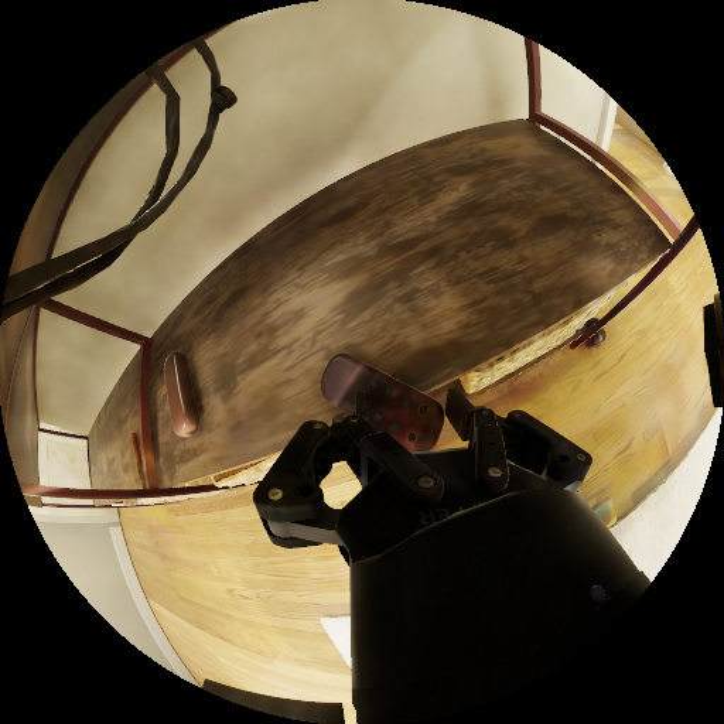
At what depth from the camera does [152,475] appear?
0.29m

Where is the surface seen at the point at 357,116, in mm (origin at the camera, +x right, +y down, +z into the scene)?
(-7, -342, 231)

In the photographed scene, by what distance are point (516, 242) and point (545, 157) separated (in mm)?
195

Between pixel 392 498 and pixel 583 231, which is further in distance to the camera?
pixel 583 231

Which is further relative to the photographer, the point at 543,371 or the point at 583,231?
the point at 543,371

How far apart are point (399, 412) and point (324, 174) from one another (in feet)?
1.18

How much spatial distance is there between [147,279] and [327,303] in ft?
1.24

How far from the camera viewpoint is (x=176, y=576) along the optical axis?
0.84 metres

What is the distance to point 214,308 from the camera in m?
0.33

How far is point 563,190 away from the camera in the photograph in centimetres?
18.1

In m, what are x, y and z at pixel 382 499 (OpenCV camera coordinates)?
(0.007, 0.045, 0.073)

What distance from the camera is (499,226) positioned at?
0.665ft

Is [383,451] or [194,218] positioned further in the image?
[194,218]

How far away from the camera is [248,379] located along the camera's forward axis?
267mm

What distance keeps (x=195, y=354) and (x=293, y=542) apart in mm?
346

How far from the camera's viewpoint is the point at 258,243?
0.33 m

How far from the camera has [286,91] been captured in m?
0.17

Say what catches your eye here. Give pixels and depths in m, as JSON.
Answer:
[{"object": "glasses case", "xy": [178, 382], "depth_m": 0.284}]
